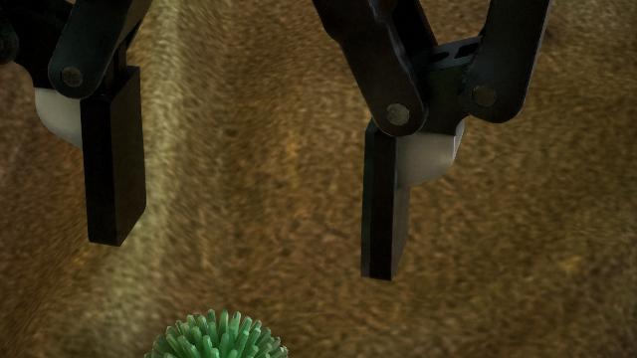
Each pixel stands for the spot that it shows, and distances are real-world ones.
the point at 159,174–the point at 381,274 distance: 5.3 in
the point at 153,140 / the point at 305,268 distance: 2.6 in
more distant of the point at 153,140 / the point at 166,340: the point at 153,140
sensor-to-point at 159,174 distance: 20.3 in
